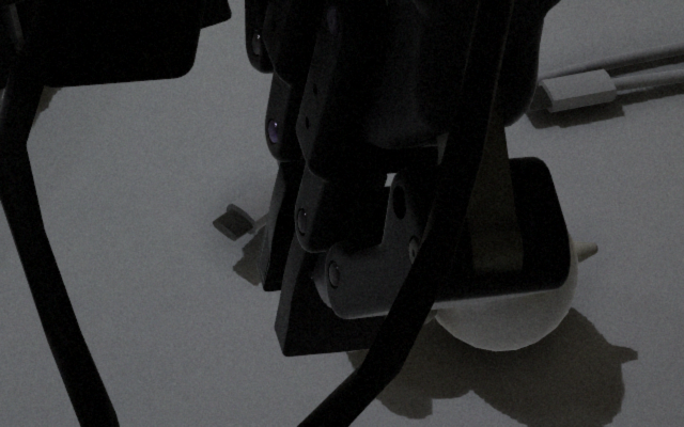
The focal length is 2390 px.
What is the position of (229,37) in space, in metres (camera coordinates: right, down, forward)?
(-0.032, -0.050, 0.677)

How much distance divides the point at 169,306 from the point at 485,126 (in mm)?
289

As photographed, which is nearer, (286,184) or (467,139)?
(467,139)

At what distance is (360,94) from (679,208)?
9.79 inches

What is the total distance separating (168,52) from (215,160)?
0.33m

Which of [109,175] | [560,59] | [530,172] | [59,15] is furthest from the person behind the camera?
[560,59]

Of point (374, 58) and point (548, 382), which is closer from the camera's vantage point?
point (374, 58)

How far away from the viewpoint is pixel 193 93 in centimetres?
66.0

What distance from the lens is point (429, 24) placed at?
0.40 metres

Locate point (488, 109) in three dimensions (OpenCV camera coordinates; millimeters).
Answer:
(20, -14, 331)

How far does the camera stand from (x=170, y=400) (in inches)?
23.28

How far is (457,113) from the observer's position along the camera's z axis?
0.33 meters

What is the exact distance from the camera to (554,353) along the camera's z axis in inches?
24.43

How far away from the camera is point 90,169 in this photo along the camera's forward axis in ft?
2.09

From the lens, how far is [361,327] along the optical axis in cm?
49.7

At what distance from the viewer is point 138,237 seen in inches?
24.55

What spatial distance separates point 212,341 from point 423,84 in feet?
0.71
